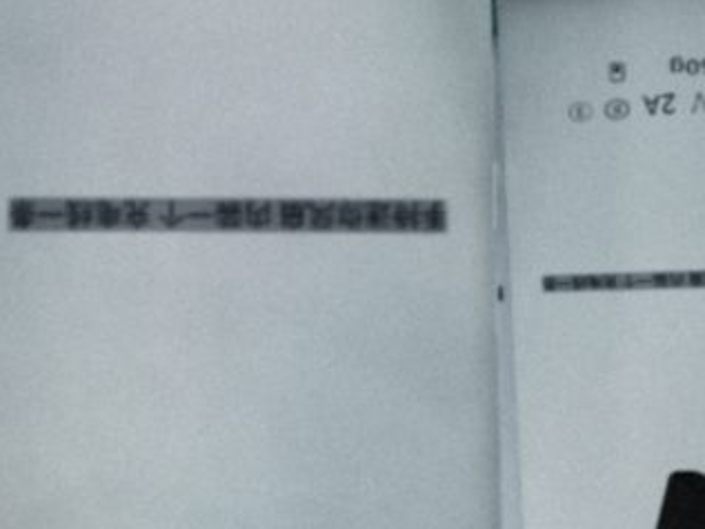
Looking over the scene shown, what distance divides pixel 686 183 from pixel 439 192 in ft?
0.462

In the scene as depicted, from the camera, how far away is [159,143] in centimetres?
12.5

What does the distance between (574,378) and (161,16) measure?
6.27 inches

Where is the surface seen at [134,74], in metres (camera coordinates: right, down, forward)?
(-0.027, -0.024, 0.126)

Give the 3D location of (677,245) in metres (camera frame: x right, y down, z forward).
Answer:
(0.077, -0.005, 0.250)

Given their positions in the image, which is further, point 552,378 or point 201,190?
point 552,378

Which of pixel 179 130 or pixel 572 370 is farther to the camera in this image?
pixel 572 370

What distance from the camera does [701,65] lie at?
25.2 cm

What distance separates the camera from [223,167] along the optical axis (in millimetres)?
126

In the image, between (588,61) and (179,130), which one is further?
(588,61)

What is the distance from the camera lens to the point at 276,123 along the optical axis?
0.417 feet

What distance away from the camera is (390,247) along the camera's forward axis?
0.416 feet

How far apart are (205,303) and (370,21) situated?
0.135 feet

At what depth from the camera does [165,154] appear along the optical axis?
0.411ft

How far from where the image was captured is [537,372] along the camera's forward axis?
0.255m

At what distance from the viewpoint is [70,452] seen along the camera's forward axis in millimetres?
121

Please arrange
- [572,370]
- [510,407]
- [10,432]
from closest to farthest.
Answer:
[10,432] < [572,370] < [510,407]

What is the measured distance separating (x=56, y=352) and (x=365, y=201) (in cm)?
4.2

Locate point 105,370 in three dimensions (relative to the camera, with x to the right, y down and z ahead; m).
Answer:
(-0.030, 0.013, 0.122)

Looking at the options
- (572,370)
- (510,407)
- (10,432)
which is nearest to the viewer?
(10,432)

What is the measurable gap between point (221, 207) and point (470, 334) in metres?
0.034

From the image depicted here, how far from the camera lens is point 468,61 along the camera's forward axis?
130 mm

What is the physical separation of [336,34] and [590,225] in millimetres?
141
